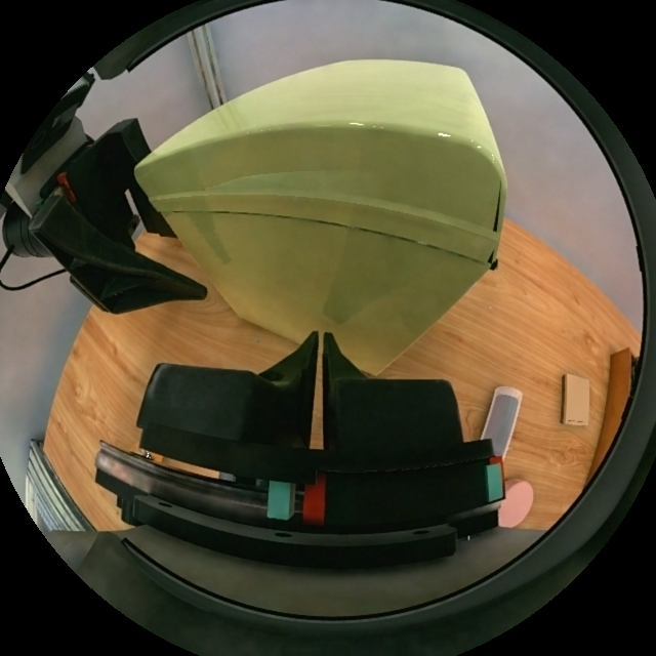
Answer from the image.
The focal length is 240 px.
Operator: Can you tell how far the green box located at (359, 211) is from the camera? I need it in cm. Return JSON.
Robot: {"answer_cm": 5.9}
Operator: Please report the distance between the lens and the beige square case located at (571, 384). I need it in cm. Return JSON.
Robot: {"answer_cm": 19.4}
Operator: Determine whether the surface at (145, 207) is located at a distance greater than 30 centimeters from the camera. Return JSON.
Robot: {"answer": false}
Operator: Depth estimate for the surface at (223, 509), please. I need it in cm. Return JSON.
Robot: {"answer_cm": 2.8}
